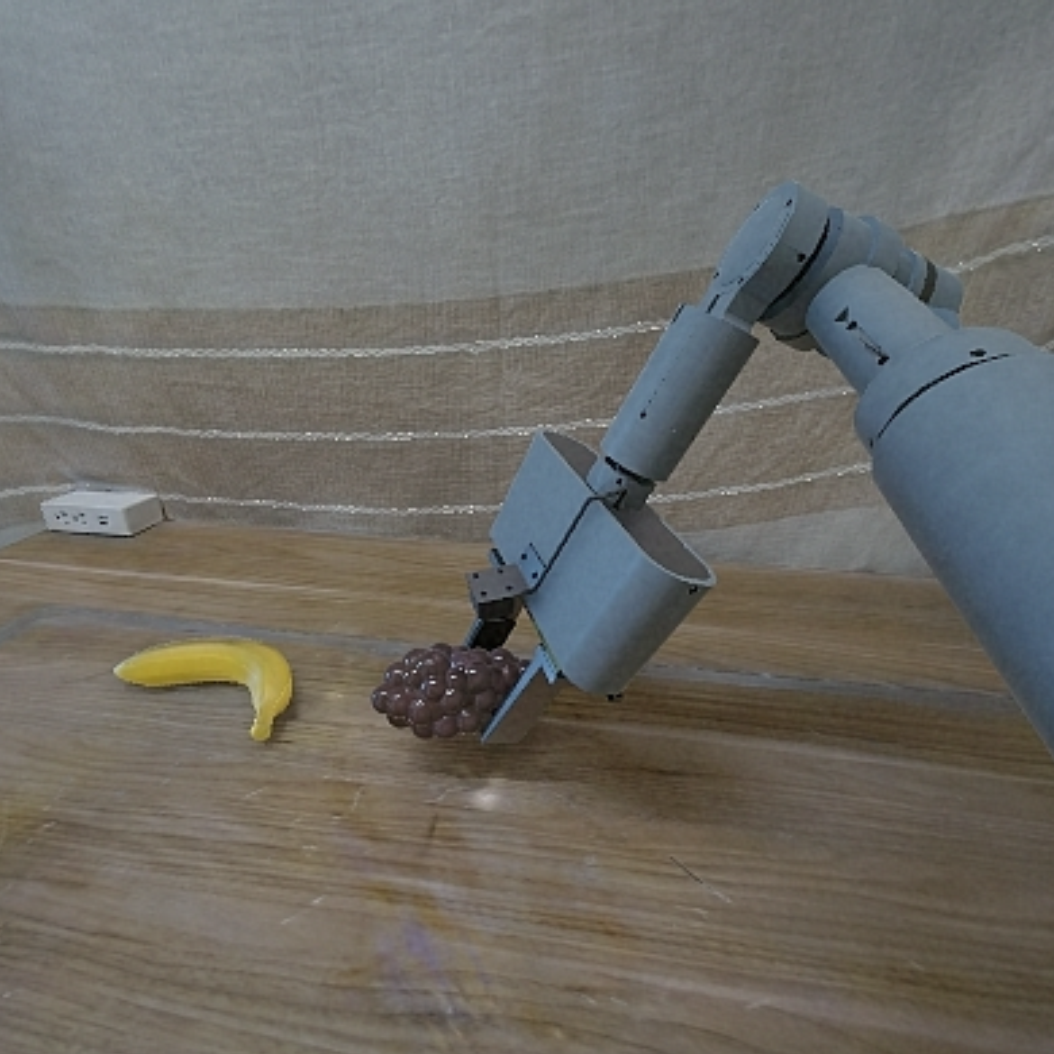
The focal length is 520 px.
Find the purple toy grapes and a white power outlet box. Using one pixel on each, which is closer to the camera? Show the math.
Purple toy grapes: pixel (417, 687), depth ≈ 34.5 cm
White power outlet box: pixel (128, 509), depth ≈ 75.5 cm
Comparison: 34.5 < 75.5
Closer: purple toy grapes
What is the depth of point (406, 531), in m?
0.77
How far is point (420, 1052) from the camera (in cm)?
23.6
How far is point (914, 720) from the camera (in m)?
0.43
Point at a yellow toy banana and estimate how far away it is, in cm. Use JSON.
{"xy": [204, 660], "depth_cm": 45.2}
